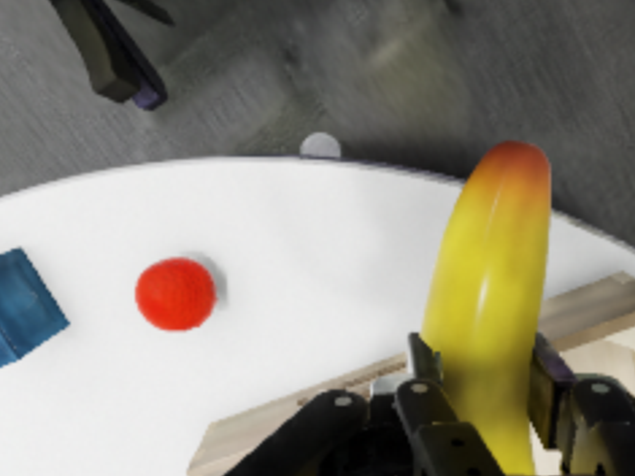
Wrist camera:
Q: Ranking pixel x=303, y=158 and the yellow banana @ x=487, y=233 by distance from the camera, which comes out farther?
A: pixel x=303, y=158
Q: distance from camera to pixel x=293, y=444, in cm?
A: 9.7 centimetres
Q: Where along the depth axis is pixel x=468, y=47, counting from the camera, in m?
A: 0.971 metres
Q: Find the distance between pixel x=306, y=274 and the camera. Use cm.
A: 31.0 centimetres
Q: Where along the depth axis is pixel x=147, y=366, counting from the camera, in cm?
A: 33.2 centimetres
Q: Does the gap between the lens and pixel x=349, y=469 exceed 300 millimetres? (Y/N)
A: N
